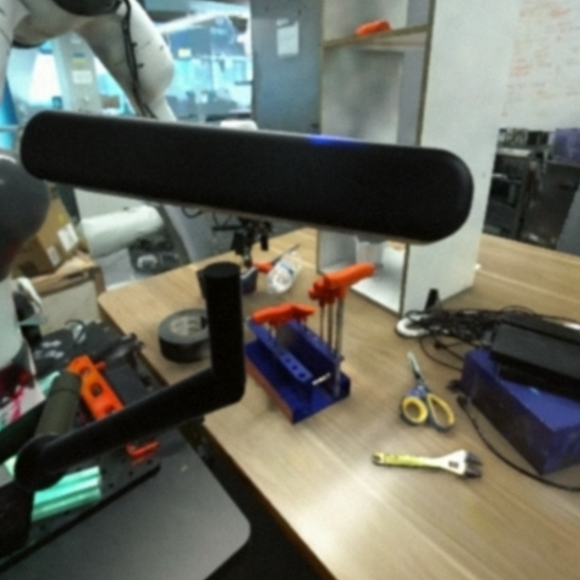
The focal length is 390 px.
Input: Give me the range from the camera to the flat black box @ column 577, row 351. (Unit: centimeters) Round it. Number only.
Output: 63
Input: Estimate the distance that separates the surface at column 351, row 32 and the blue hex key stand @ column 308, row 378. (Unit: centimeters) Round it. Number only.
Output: 81
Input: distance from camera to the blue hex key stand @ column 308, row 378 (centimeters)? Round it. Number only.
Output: 64
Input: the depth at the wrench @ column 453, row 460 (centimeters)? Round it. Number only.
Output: 60
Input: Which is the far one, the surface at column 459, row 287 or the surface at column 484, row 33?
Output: surface at column 459, row 287
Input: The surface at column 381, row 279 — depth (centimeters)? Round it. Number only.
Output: 107
